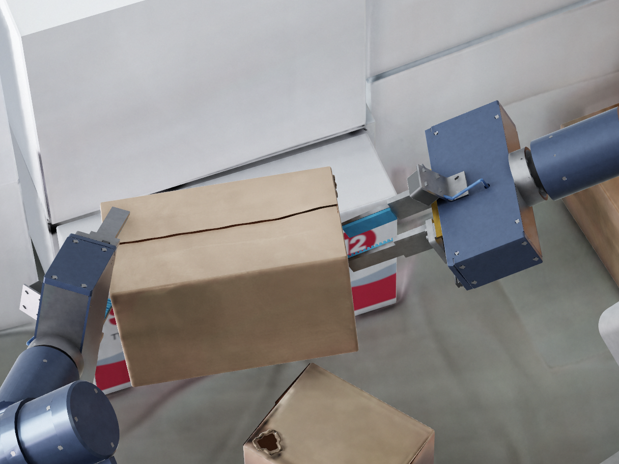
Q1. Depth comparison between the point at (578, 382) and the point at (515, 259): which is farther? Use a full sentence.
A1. Between the point at (578, 382) and the point at (515, 259), the one lying at greater depth is the point at (578, 382).

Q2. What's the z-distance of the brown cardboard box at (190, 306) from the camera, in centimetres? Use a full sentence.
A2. The estimated depth of the brown cardboard box at (190, 306) from the camera is 227 cm.

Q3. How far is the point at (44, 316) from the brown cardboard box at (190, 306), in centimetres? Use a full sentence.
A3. A straight line from the point at (44, 316) to the brown cardboard box at (190, 306) would be 17 cm long.

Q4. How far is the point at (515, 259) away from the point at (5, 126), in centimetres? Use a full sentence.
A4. Measured in 3D, the distance from the point at (515, 259) to the point at (5, 126) is 54 cm.

